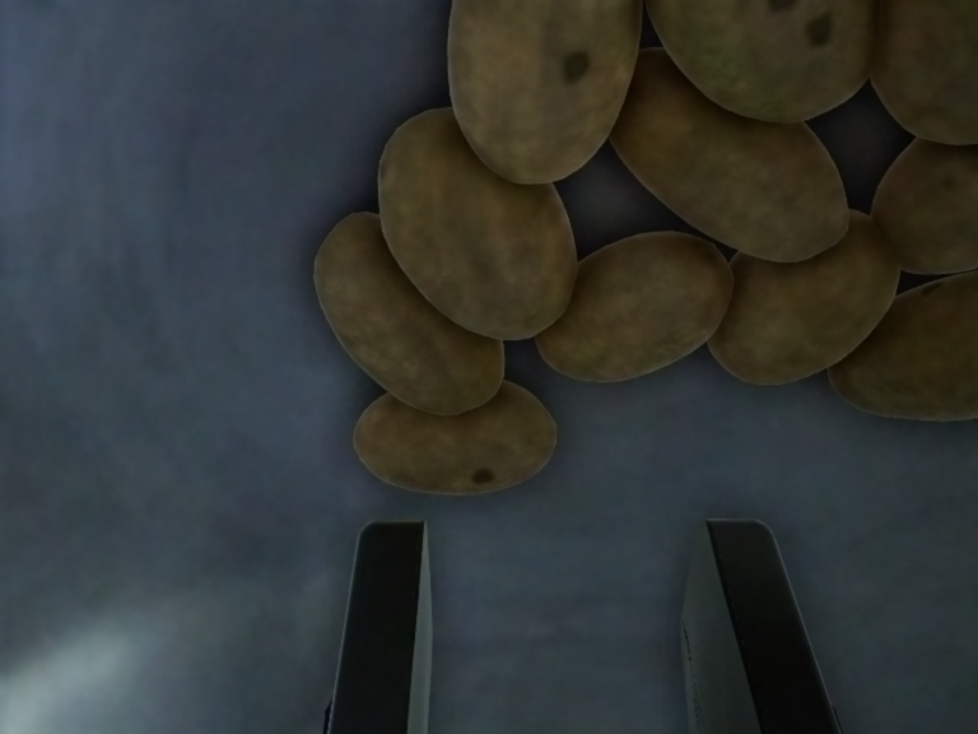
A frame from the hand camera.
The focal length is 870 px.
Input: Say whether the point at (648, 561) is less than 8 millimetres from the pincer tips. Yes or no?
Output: no
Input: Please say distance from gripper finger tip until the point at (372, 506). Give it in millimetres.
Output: About 25 millimetres.
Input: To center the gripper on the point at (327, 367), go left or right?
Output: From what I can see, left.
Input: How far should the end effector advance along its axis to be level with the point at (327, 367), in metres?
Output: I'd say 0.012 metres.
